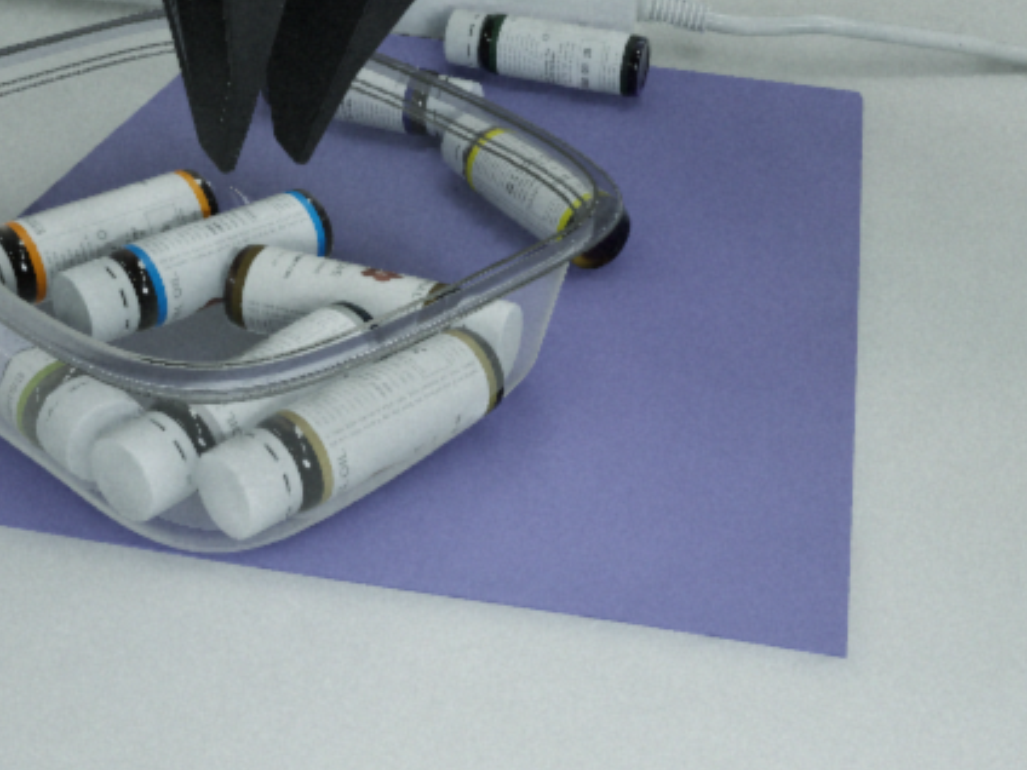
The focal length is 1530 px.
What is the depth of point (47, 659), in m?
0.31
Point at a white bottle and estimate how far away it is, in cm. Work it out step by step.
Position in the image: (555, 44)
Opposite edges: (479, 41), (649, 68)
Apparent size = √((649 - 479)² + (68 - 41)²) = 172 px
Physical size ≈ 6.6 cm
Distance = focal length · physical size / apparent size = 1530 · 6.6 / 172 = 58.7 cm
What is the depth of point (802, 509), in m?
0.37
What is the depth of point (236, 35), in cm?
33.6
